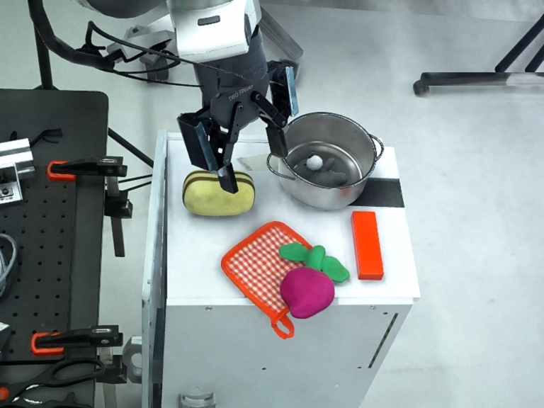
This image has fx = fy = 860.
- the spot at 455,161 distance from viewpoint: 2.250 metres
- camera range to the spot at 464,263: 2.062 metres
- distance from camera to the red checked cloth at 256,267: 1.009 metres
- the pink plush toy at 307,282 range from camera: 0.956 metres
- the spot at 362,295 distance from lens: 1.011 metres
- relative depth the red block at 362,245 wrt the spot at 165,19: 0.149 metres
- farther from lens, the spot at 487,240 or the black scissors at 6,393: the spot at 487,240
- depth of the spot at 100,163: 1.178 metres
